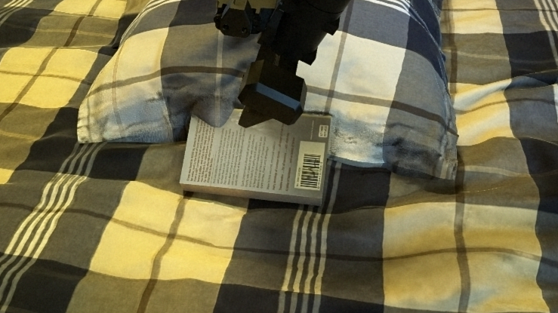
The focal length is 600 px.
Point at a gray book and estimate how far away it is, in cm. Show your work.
Pixel: (284, 167)
Edge pixels: (185, 146), (326, 161)
Size in the image = √((326 − 185)² + (161 − 146)²) = 142 px
Real size ≈ 17.1 cm
Distance = focal length × real size / size in the image = 600 × 17.1 / 142 = 72.3 cm
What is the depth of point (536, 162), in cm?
69.7
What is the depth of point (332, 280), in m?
0.612
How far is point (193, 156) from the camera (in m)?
0.732
